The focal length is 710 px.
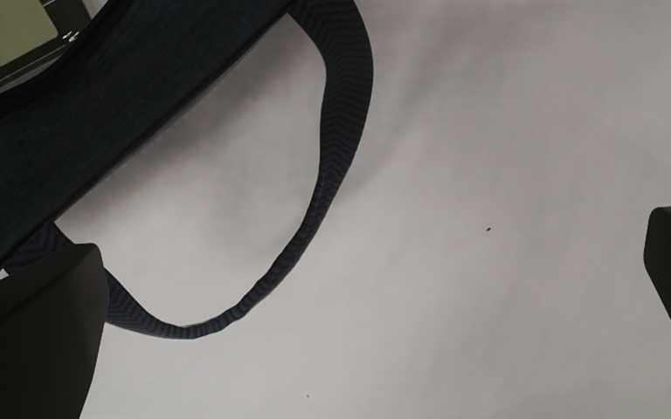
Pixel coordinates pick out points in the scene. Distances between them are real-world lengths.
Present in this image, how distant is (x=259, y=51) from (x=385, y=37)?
68mm

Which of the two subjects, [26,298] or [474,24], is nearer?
[26,298]

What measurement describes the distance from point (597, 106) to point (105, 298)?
35.5 cm

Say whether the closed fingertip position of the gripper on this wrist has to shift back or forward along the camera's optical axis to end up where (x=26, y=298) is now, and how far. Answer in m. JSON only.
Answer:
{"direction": "back", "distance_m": 0.028}

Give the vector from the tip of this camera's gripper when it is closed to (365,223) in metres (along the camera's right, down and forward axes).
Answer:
(0.009, 0.000, 0.261)

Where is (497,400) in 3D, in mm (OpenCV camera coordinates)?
(90, 105, 391)

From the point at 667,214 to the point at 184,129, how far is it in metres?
0.279

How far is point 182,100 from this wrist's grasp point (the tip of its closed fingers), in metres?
0.099

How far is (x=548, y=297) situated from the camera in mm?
398

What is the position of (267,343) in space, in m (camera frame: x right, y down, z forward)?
(-0.035, 0.069, 0.363)

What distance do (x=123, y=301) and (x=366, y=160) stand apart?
18.3cm

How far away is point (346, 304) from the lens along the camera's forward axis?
1.220ft

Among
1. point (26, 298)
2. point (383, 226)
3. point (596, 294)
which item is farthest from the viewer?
point (596, 294)

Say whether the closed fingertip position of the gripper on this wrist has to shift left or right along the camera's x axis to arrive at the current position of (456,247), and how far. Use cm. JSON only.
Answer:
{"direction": "right", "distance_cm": 5.9}

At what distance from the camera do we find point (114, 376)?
1.135 feet

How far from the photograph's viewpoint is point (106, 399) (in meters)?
0.345

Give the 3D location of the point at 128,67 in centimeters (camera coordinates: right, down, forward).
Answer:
(-6.0, -4.2, 20.7)

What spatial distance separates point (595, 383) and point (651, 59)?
19.0 centimetres

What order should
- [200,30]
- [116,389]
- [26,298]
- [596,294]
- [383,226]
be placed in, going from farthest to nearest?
[596,294] → [383,226] → [116,389] → [200,30] → [26,298]

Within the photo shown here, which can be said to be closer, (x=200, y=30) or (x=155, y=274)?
(x=200, y=30)

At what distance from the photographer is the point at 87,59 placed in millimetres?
216

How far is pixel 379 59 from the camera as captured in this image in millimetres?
375

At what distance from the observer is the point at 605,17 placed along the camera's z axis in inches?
15.94

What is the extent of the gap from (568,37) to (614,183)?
8.8 centimetres

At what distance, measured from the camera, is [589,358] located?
0.404 meters

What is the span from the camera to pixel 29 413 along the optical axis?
0.085 m

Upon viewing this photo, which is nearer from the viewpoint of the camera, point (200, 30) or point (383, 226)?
point (200, 30)
